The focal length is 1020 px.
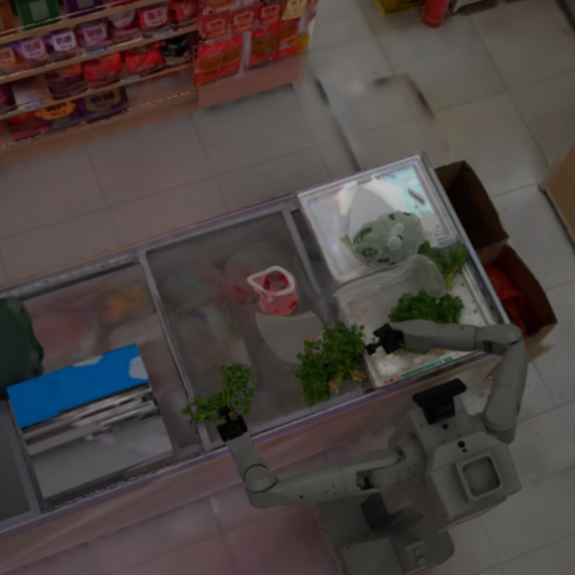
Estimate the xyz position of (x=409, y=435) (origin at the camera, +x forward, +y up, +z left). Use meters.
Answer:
(3.420, -0.499, -0.413)

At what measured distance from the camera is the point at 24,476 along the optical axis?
3961 mm

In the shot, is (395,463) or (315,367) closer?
(395,463)

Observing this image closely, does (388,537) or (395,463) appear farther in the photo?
(388,537)

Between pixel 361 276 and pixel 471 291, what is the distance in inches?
18.99

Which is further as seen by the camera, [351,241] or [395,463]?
[351,241]

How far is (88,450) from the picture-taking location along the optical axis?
3939 mm

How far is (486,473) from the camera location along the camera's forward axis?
321.8 centimetres

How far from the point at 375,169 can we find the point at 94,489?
184.7 cm

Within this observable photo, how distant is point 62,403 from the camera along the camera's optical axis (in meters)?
3.93

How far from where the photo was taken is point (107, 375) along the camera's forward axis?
3990 millimetres

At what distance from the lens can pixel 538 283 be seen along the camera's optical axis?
4657 mm

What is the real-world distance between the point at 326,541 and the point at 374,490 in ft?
4.70

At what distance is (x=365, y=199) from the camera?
14.894 feet

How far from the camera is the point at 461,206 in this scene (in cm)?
510.7

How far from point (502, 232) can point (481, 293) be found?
51.0cm

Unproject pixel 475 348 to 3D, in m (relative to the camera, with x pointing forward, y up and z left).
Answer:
(3.829, -0.231, -0.711)

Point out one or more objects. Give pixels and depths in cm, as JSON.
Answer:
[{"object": "box", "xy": [75, 451], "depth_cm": 393.2}, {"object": "freezer", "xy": [190, 266], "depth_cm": 435.5}]
